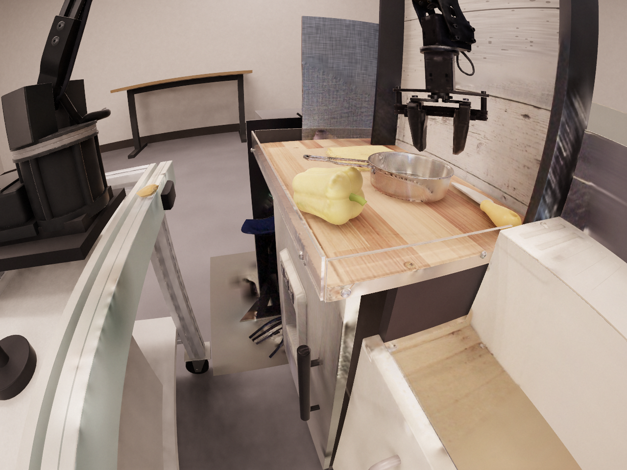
Answer this for the image: point [440, 191] closer to the camera than the knife at [508, 218]?
no

Depth estimate for the dark blue cloth at [263, 224], please. Give it in m.
0.784

How far away does the silver metal pot at [398, 181] sit from the point where this was shot in m?
0.287

Depth of point [317, 175] from the viewer in m?
0.241

Please verify whether the lens is less than 0.17 meters from the yellow bell pepper at [335, 195].
no

Say whether point [336, 376] sits closer to the lens than point [164, 335] does.
yes

Distance of point [278, 448] from the lens in m?
0.511

